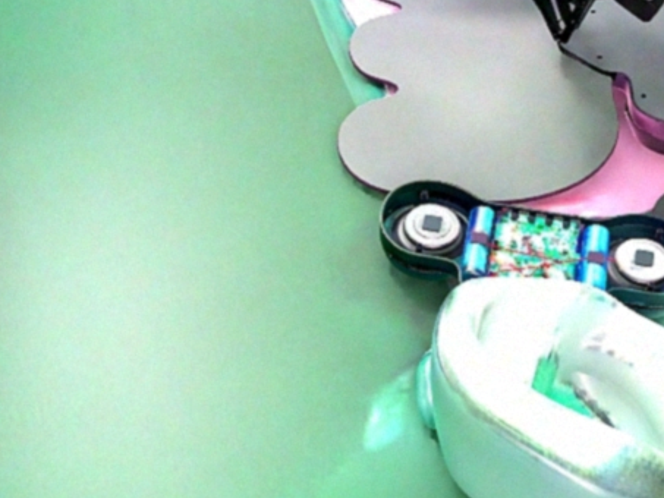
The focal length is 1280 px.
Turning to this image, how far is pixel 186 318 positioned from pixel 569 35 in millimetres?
462

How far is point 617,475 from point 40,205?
1.802ft

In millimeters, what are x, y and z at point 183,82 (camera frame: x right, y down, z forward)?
(-140, -159, 1224)

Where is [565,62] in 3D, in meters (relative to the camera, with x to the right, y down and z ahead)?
(0.224, -0.179, 1.209)

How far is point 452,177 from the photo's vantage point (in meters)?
1.134

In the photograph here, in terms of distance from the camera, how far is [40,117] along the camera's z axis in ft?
3.876

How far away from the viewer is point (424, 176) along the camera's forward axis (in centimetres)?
113.5

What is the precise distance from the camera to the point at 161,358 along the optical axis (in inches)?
39.36

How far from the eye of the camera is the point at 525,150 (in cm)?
115.1

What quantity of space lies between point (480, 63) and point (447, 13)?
9.2 cm

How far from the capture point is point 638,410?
0.973m

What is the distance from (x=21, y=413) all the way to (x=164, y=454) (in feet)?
0.366

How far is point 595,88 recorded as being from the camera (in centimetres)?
118.3

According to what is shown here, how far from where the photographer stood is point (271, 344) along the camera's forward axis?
1012mm

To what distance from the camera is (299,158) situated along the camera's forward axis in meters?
1.158

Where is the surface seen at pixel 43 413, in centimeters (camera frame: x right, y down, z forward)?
(-21.0, 11.9, 96.2)
